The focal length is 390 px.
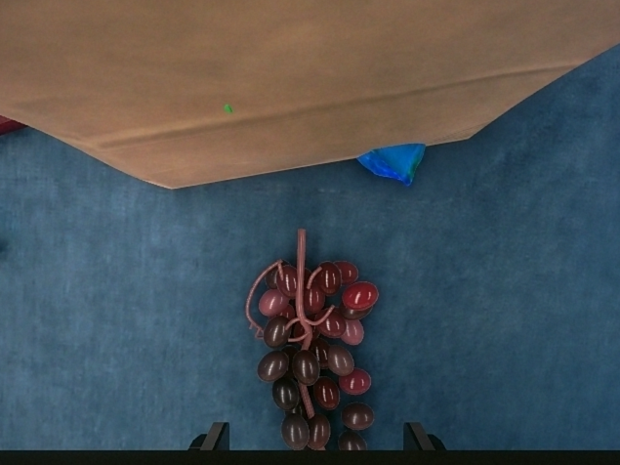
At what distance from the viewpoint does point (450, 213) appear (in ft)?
0.882

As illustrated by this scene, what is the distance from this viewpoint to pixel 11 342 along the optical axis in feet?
0.882

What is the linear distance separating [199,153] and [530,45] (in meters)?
0.146

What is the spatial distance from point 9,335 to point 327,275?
226mm

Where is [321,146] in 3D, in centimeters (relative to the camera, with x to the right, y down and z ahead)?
(0.7, -4.8, 21.5)

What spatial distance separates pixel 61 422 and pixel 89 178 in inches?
6.72

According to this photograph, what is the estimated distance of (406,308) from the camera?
10.62 inches

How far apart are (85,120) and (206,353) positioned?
17.9 cm

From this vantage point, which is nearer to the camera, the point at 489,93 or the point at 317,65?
the point at 317,65

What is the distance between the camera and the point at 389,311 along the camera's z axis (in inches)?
10.62

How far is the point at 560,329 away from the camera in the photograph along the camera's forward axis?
10.65 inches

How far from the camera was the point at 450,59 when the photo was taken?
12.9 cm

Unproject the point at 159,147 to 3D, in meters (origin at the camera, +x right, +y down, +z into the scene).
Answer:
(-0.069, -0.039, 0.178)

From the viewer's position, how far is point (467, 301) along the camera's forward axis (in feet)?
0.886

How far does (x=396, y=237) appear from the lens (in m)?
0.269

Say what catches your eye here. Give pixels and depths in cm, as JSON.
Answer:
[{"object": "dark red grapes", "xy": [297, 436], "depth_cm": 22.8}, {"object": "blue pouch", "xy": [385, 166], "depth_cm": 24.9}]

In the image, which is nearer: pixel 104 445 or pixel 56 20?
pixel 56 20

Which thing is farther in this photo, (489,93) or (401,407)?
(401,407)
